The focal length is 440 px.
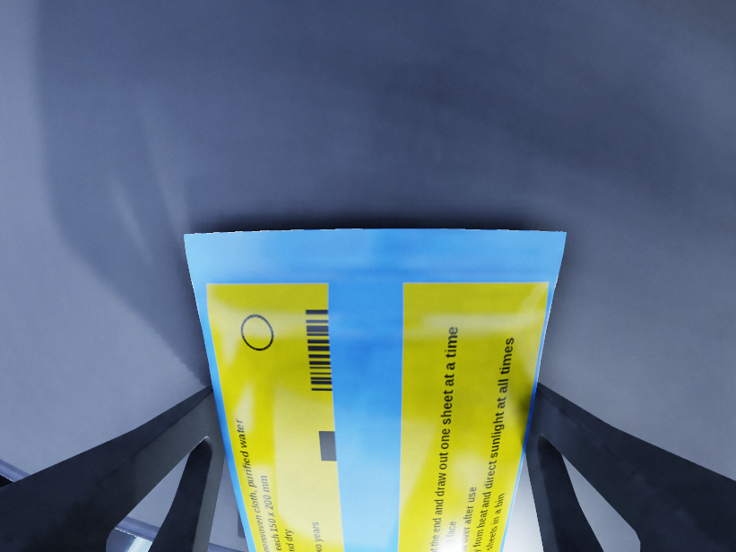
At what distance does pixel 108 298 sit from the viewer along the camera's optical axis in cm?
11.1

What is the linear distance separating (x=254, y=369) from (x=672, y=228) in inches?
4.69

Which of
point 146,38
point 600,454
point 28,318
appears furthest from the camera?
point 28,318

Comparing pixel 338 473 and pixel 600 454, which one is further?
pixel 338 473

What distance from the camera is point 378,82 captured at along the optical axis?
97mm

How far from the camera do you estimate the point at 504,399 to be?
3.82 inches

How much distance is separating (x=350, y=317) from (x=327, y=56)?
0.062 m

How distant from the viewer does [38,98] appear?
0.096 meters

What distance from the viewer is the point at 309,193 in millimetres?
104

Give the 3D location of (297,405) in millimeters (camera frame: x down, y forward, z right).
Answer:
(30, 98, -17)

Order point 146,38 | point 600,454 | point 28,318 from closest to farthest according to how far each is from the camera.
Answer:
1. point 600,454
2. point 146,38
3. point 28,318

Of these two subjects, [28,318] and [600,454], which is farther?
[28,318]

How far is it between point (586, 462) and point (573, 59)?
95mm

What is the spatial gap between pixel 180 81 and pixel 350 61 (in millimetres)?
43

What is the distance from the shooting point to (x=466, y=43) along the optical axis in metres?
0.094

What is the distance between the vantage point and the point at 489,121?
0.099 metres

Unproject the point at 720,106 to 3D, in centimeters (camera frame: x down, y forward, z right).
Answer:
(-5.2, 9.4, 10.5)

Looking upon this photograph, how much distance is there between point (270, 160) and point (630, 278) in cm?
10.2

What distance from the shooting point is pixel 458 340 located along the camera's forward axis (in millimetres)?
93

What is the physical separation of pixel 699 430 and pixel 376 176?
0.145m

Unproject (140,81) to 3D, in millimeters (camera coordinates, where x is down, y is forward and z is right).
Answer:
(-52, 96, -60)

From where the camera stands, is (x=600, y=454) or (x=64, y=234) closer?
(x=600, y=454)

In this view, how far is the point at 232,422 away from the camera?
0.334 ft
